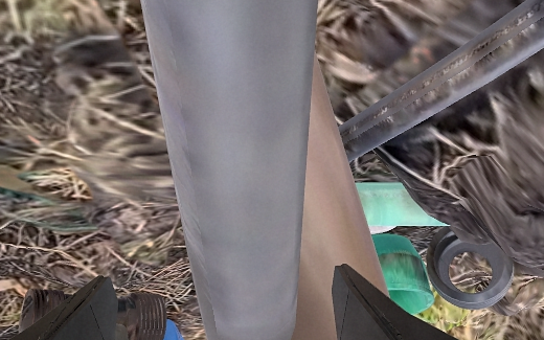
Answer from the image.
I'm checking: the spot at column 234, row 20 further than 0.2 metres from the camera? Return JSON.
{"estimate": false}
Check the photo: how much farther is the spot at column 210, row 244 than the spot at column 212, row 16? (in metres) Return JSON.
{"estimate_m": 0.047}
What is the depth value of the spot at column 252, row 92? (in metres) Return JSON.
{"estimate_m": 0.099}
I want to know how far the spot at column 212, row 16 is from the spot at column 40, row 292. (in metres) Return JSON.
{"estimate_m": 0.415}
